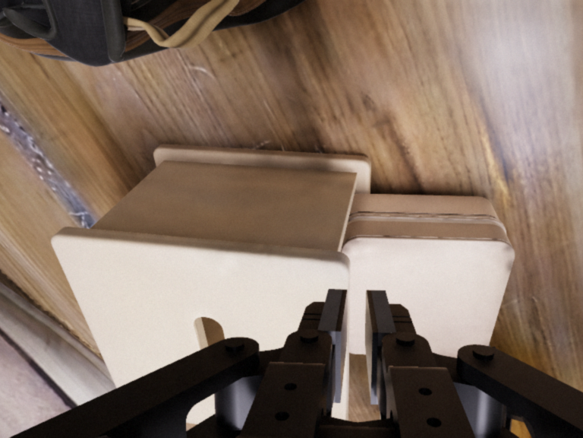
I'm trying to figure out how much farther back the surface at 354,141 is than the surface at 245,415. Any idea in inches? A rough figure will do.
Looks like 7 in.
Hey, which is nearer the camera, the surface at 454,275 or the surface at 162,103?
The surface at 454,275 is closest.
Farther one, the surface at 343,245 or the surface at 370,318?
The surface at 343,245, by depth.
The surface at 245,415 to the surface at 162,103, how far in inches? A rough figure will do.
I'd say 9 in.
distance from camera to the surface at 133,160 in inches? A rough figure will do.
Maybe 13 in.
